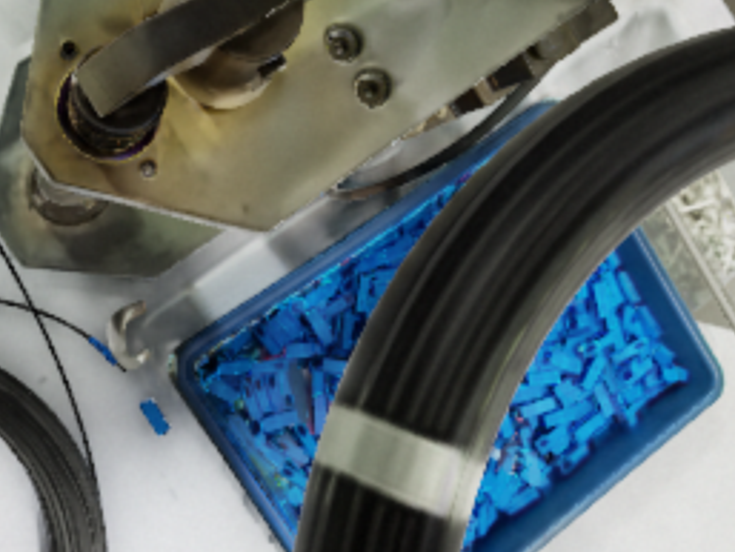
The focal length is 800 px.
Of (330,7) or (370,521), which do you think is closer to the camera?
(370,521)

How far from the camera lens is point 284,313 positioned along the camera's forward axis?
50.1cm

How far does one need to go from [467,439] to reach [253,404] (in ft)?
1.18

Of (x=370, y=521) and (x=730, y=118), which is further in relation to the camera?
(x=730, y=118)

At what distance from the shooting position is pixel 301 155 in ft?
0.96

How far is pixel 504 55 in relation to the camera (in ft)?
1.08

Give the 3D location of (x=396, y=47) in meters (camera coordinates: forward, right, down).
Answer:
(0.311, 0.007, -0.088)

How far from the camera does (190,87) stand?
10.45 inches

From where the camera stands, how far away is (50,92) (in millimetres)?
254

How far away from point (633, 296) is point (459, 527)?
0.48m

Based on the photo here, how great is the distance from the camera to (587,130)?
0.17 metres

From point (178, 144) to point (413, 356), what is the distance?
15.1 cm

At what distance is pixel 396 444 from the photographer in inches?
6.02

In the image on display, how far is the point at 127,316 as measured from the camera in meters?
0.46

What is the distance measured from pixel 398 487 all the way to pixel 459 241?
1.95 inches

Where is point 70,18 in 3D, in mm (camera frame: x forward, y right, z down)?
(258, -103, -89)

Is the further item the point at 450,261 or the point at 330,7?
the point at 330,7

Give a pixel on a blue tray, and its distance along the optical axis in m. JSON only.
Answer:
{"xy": [647, 424], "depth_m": 0.598}
